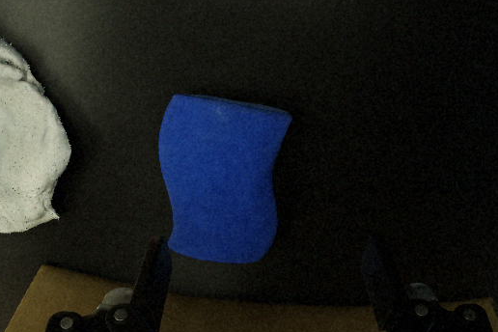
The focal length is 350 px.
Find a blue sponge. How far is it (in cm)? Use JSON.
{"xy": [236, 143], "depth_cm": 18.3}
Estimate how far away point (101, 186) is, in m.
0.226
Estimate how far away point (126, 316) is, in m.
0.098
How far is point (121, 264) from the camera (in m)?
0.261
